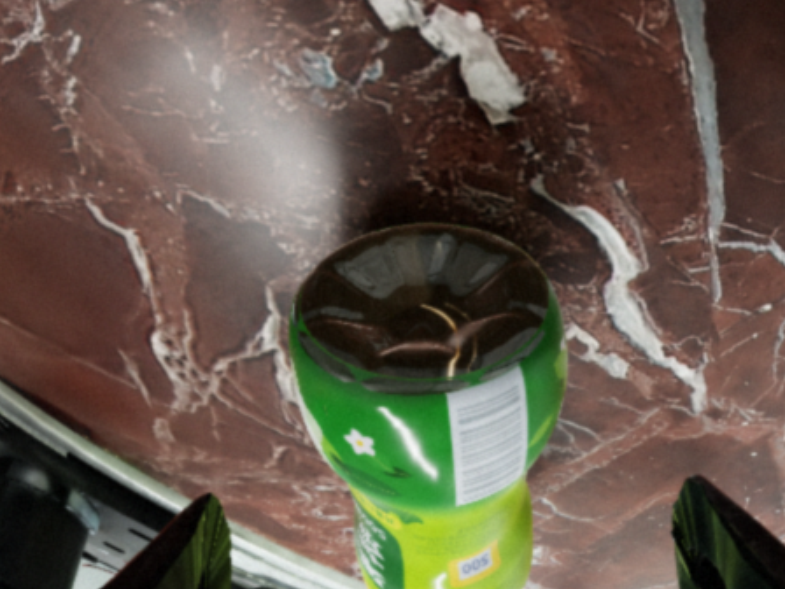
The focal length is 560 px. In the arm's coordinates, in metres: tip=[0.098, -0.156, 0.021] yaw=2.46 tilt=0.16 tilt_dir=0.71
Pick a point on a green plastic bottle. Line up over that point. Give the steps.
Green plastic bottle: pixel (437, 430)
Going straight down, the gripper lands at: (449, 470)
Error right in the picture: about -0.002 m
Error up in the picture: about 0.012 m
Picture right, in the arm's axes = (cos(yaw), sin(yaw)) = (cos(2.46), sin(2.46)) = (-0.777, 0.630)
Picture up, in the arm's axes = (-sin(yaw), cos(yaw)) = (-0.630, -0.777)
Move = error right * picture right + error up * picture up = -0.002 * (-0.777, 0.630) + 0.012 * (-0.630, -0.777) = (-0.006, -0.011) m
Goal = tip + move = (0.098, -0.156) + (-0.006, -0.011) = (0.092, -0.167) m
Length of the move = sqrt((-0.006)^2 + (-0.011)^2) = 0.013 m
Lined up before the move (within 0.02 m)? 0.013 < 0.02, so yes
